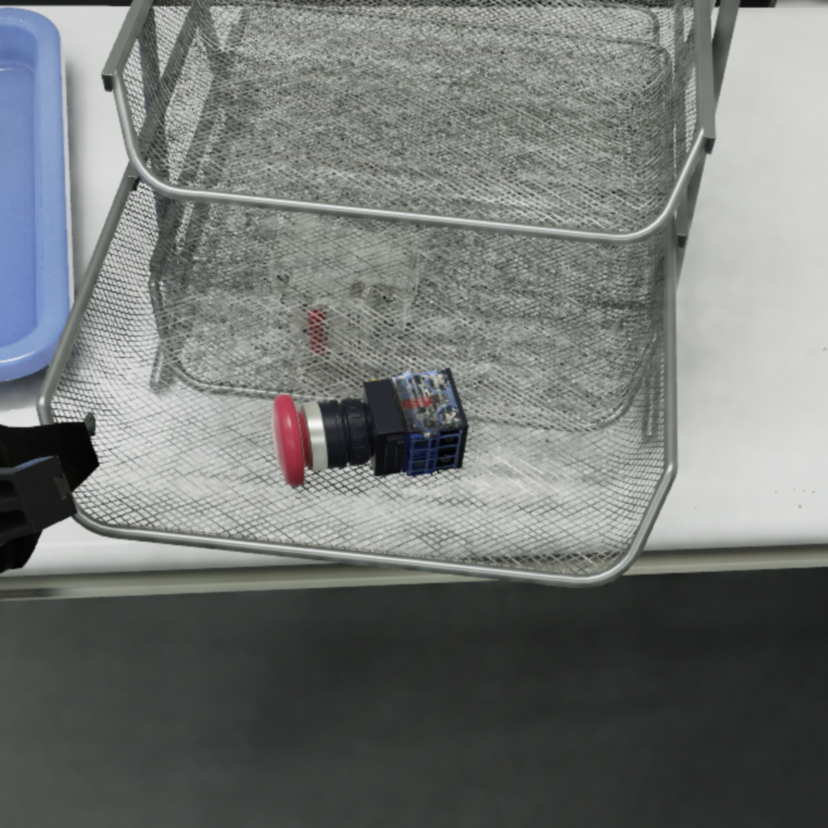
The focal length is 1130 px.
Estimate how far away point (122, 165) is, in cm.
74.8
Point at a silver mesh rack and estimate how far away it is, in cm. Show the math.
Location: (708, 57)
Edges: (118, 187), (682, 268)
Span in pixels = sqrt((682 - 118)**2 + (268 - 187)**2) = 570 px
True span ~ 27.6 cm
Depth = focal length * true span / span in pixels = 1130 * 27.6 / 570 = 54.7 cm
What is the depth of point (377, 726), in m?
1.375
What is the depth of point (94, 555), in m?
0.591
